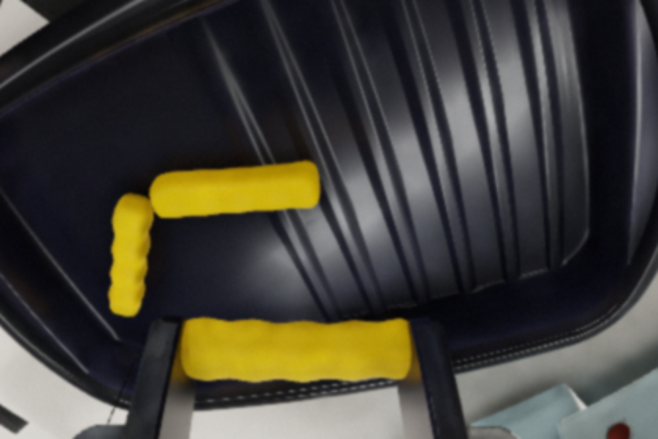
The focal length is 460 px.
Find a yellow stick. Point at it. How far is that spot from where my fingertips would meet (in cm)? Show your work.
Where the fingertips would meet: pixel (296, 335), depth ≈ 10.5 cm
Yellow stick: pixel (384, 344), depth ≈ 9.5 cm
Forward = object depth - fingertip depth = 9.5 - 10.5 = -1.0 cm
Right of the fingertips ≈ 1.9 cm
Down from the fingertips ≈ -0.1 cm
Total distance = sqrt(forward^2 + right^2 + down^2) = sqrt((-1.0)^2 + 1.9^2 + (-0.1)^2) = 2.1 cm
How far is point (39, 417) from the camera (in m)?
0.280
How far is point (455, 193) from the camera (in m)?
0.139
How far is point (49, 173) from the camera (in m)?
0.150
